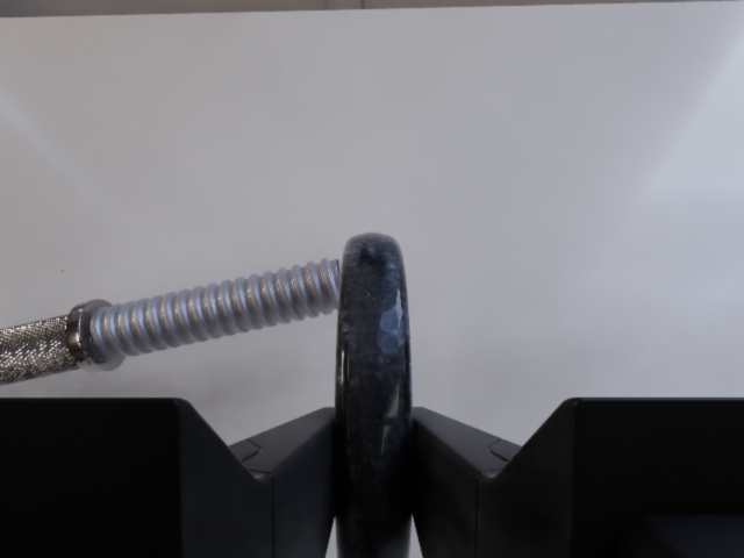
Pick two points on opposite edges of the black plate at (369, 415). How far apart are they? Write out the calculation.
True size: about 1.5 cm
Edges: (335, 395), (412, 395)
Size in the image = 412 - 335 = 77 px
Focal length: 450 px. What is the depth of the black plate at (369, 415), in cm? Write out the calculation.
Depth = focal length * true size / size in the image = 450 * 1.5 / 77 = 8.8 cm
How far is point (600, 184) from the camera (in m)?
0.272
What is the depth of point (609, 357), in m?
0.222
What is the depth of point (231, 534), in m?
0.043
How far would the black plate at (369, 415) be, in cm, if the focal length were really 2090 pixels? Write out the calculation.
Depth = focal length * true size / size in the image = 2090 * 1.5 / 77 = 40.7 cm
